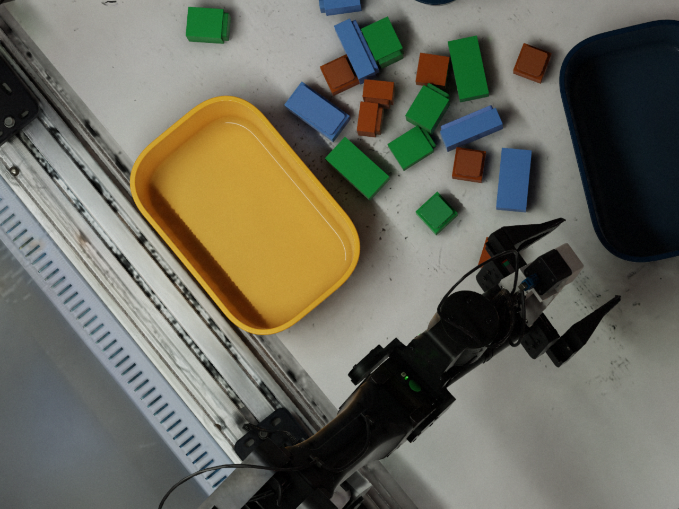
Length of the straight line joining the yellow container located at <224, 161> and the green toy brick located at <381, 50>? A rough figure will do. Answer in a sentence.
Measured in 3D, the distance from the yellow container located at <224, 161> to the green toy brick located at <381, 50> is 0.2 m.
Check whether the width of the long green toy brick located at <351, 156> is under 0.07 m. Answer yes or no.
yes
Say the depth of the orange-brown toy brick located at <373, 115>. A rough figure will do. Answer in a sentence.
Relative to the camera, the orange-brown toy brick located at <373, 115> sits at a depth of 2.8 m.
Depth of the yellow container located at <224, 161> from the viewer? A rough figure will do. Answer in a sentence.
From the viewpoint of this photo, the yellow container located at <224, 161> is 2.8 m away.
